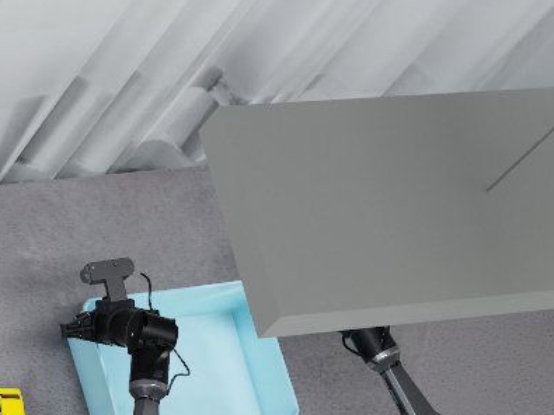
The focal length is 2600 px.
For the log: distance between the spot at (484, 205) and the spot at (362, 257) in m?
~0.15 meters.
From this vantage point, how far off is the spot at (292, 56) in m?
~4.11 meters.
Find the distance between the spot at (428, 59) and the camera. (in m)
~4.38 meters.
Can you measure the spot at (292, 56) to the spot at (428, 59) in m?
~0.36 meters.
